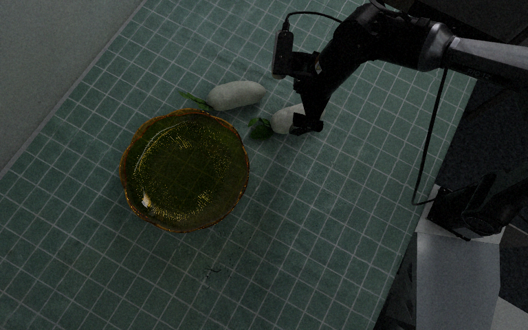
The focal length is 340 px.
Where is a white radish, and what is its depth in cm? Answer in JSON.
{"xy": [280, 126], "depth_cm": 71.9}
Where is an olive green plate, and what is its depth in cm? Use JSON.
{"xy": [170, 190], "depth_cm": 68.9}
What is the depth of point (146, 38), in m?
0.803
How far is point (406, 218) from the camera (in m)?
0.720
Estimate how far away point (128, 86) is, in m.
0.767
